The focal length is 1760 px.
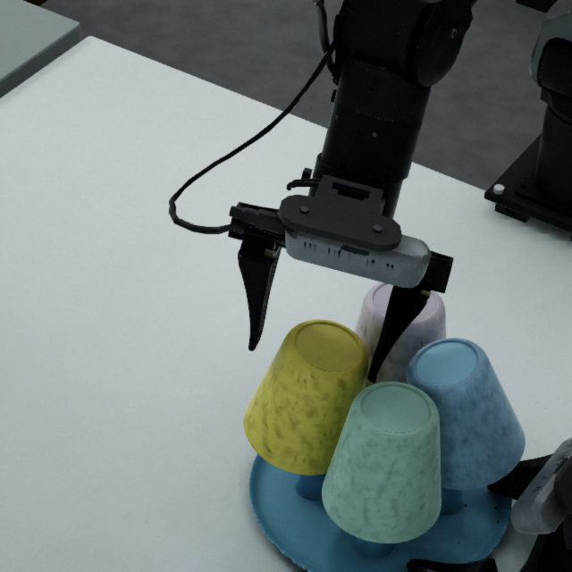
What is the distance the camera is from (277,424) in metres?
1.171

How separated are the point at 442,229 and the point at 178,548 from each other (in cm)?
41.7

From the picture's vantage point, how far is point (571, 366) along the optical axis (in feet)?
4.465

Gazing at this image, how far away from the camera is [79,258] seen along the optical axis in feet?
4.727

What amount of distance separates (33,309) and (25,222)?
0.371 feet

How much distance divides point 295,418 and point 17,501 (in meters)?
0.217

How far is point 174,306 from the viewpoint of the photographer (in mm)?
1399

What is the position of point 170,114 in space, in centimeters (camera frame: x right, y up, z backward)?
(-10.5, 15.6, -160.3)

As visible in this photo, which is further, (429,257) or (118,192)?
(118,192)

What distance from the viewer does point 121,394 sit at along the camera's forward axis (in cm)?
132.0

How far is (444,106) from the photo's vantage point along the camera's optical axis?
2.965 m

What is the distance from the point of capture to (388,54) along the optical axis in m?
1.067

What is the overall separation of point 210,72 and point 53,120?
1.448 meters

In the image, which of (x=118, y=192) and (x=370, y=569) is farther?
(x=118, y=192)

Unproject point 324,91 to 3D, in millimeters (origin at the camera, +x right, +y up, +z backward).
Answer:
(66, 330, -2988)

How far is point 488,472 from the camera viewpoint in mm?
1173

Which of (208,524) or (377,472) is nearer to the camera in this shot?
(377,472)
